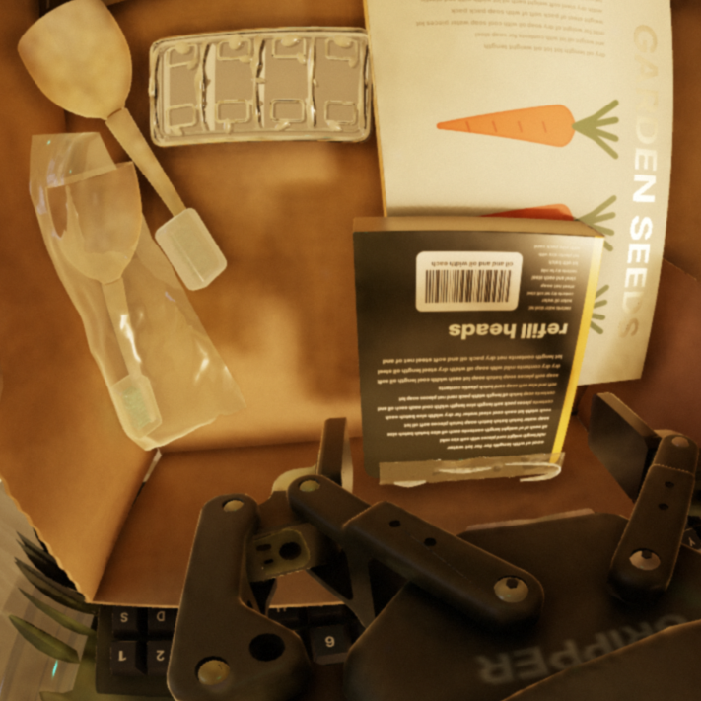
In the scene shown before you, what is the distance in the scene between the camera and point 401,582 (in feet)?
0.32

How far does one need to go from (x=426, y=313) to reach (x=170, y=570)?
0.15 meters

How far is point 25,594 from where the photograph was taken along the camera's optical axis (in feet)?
0.55

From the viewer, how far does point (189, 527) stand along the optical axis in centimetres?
19.4

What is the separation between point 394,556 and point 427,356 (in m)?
0.09

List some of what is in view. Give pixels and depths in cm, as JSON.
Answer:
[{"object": "clear blade tray", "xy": [254, 84], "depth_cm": 14.9}, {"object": "white box", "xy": [570, 24], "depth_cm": 12.1}, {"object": "small black carton", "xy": [433, 355], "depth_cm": 16.0}]

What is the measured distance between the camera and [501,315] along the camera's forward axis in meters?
0.15

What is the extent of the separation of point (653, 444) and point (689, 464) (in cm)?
1.8

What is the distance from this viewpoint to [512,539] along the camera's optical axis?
8.7 centimetres

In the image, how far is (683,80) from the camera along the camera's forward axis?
0.15 m

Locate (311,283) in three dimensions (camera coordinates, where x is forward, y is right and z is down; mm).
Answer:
(201, -17, -29)

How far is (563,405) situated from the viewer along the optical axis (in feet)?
0.56

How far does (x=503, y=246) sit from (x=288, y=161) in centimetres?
9.1

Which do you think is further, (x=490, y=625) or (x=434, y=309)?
(x=434, y=309)

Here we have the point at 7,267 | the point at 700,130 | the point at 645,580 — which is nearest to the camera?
the point at 645,580

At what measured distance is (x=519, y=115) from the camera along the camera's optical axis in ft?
0.46

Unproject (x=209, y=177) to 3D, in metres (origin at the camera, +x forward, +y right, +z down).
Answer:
(0.178, -0.057, -0.070)

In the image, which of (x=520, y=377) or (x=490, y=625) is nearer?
(x=490, y=625)
